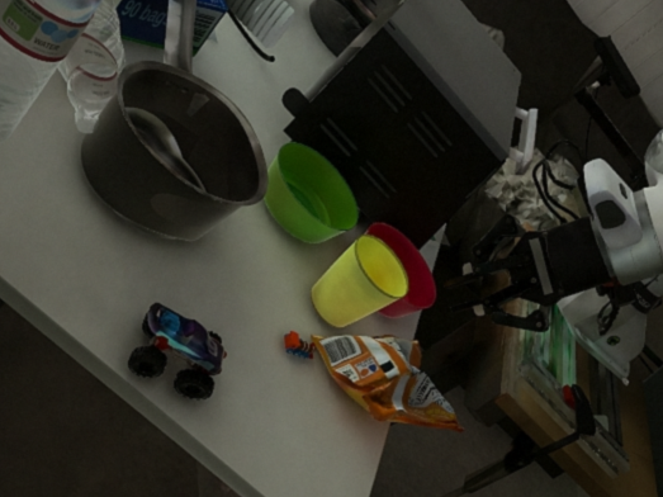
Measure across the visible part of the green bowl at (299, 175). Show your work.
True size ≈ 10.6 cm
Edges: (275, 158), (339, 233)
Size in the image = √((339 - 275)² + (233 - 158)²) = 99 px
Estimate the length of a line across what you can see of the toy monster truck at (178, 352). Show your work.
True size ≈ 5.8 cm
Edges: (151, 340), (220, 372)
Size in the image = √((220 - 151)² + (372 - 340)²) = 76 px
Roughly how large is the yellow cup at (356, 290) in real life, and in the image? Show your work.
True size ≈ 10.5 cm
Edges: (325, 322), (394, 253)
Size in the image = √((394 - 325)² + (322 - 253)²) = 98 px
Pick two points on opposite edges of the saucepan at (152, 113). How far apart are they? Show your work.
True size ≈ 13.5 cm
Edges: (83, 138), (219, 90)
Size in the image = √((219 - 83)² + (138 - 90)²) = 144 px
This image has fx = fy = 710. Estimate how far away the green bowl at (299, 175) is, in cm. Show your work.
Distance = focal length · true size / size in the image = 710 · 10.6 / 99 = 76.0 cm
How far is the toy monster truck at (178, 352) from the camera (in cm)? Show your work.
Distance = focal length · true size / size in the image = 710 · 5.8 / 76 = 54.2 cm
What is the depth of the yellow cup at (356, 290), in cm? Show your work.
Distance = focal length · true size / size in the image = 710 · 10.5 / 98 = 76.1 cm
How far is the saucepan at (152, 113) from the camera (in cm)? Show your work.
Distance = focal length · true size / size in the image = 710 · 13.5 / 144 = 66.6 cm
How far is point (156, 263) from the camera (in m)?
0.616
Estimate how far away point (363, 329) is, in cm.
79.9
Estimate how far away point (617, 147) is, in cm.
178.1
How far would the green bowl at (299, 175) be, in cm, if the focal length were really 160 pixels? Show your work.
Distance = focal length · true size / size in the image = 160 · 10.6 / 99 = 17.1 cm
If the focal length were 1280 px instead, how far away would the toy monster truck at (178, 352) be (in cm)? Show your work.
Distance = focal length · true size / size in the image = 1280 · 5.8 / 76 = 97.7 cm
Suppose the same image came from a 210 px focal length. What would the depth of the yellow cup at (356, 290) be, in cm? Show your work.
Distance = focal length · true size / size in the image = 210 · 10.5 / 98 = 22.5 cm
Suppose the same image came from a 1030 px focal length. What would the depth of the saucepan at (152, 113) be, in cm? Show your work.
Distance = focal length · true size / size in the image = 1030 · 13.5 / 144 = 96.6 cm
